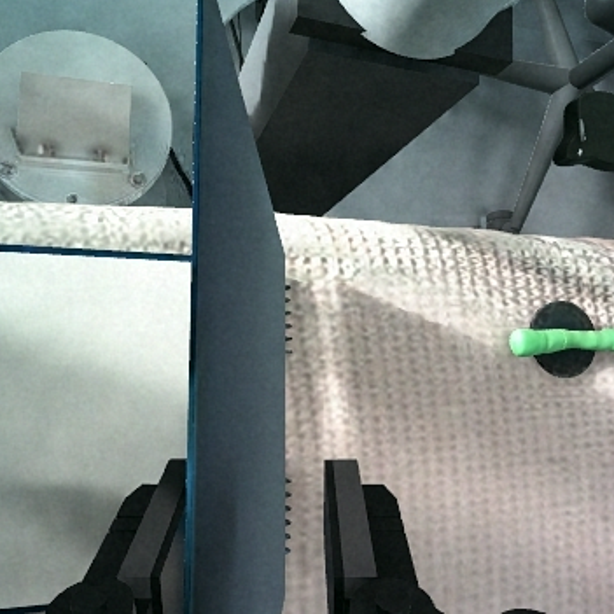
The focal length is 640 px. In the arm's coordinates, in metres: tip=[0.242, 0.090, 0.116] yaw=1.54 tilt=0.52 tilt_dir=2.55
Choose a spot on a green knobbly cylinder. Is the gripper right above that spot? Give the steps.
Green knobbly cylinder: pixel (595, 340)
Going straight down, the gripper lands at: (232, 490)
Gap right in the picture: about 0.311 m
Gap up in the picture: about 0.063 m
Picture right, in the arm's axes = (cos(yaw), sin(yaw)) = (cos(1.54), sin(1.54)) = (0.031, 1.000)
Picture up, in the arm's axes = (-sin(yaw), cos(yaw)) = (-1.000, 0.031)
Move = gap right * picture right + gap up * picture up = 0.311 * (0.031, 1.000) + 0.063 * (-1.000, 0.031) = (-0.053, 0.313) m
Target = tip + move = (0.242, 0.090) + (-0.053, 0.313) = (0.189, 0.403) m
Distance to move = sqrt((-0.053)^2 + 0.313^2) = 0.317 m
Lined up (within 0.02 m)? 0.317 >= 0.02, so no
